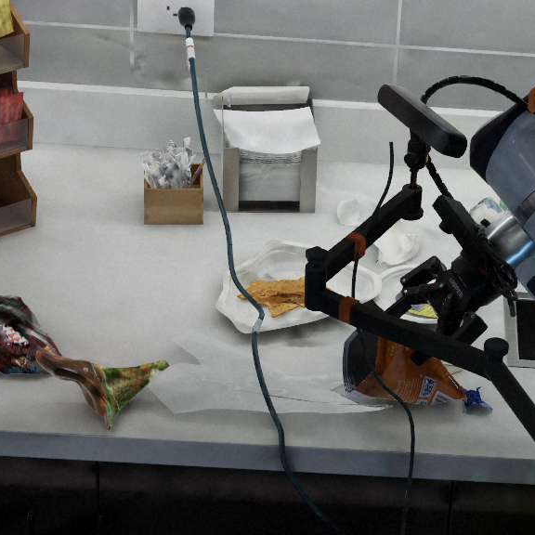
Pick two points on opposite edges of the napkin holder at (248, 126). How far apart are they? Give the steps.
Real size: about 14.2 cm
Opposite edges: (221, 150), (317, 150)
Size in the image = 317 - 221 = 96 px
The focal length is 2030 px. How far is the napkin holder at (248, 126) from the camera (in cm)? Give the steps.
Depth = focal length * real size / size in the image = 2030 * 14.2 / 96 = 300.3 cm
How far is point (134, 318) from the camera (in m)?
2.793
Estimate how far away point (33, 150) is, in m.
3.157
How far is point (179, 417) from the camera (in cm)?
261.1
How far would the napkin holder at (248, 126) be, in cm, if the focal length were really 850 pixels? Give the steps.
Depth = focal length * real size / size in the image = 850 * 14.2 / 96 = 125.7 cm
